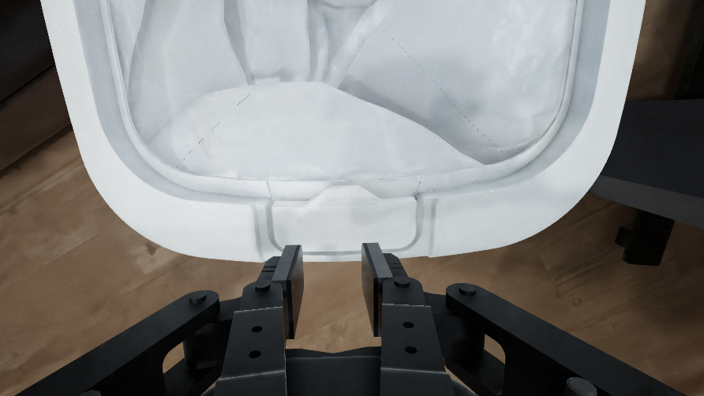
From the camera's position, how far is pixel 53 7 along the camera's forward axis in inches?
6.89

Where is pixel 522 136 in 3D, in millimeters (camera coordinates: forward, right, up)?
(234, 107, 39)

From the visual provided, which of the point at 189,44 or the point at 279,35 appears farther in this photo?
the point at 279,35

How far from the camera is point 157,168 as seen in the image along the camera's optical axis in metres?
0.215

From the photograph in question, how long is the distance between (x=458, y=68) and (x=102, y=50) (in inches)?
8.53

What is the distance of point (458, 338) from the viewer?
0.350 ft

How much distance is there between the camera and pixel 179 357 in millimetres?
870

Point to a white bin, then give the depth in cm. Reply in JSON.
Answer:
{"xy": [569, 145], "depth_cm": 20.1}

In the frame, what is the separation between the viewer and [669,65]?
29.89 inches

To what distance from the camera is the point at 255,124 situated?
0.823 feet

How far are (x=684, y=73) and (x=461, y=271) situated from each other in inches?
22.14

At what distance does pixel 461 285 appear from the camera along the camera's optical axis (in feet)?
0.360

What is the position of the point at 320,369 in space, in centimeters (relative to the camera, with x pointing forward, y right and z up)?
(7.8, -0.7, -3.7)

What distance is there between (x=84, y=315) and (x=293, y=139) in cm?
90.7

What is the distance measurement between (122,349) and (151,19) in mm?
244

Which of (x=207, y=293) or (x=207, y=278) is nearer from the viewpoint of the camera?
(x=207, y=293)

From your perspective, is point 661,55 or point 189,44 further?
point 661,55

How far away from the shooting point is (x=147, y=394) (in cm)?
8.3
